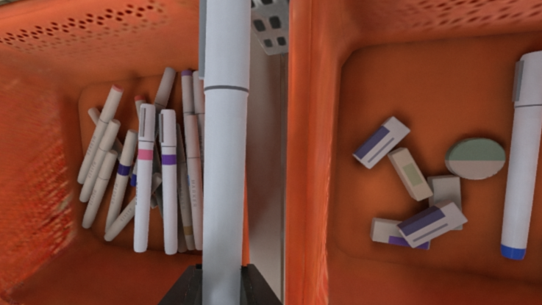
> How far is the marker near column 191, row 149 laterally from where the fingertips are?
left 0.032 m
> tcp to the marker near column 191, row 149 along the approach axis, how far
0.158 m
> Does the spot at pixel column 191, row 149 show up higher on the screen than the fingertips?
yes
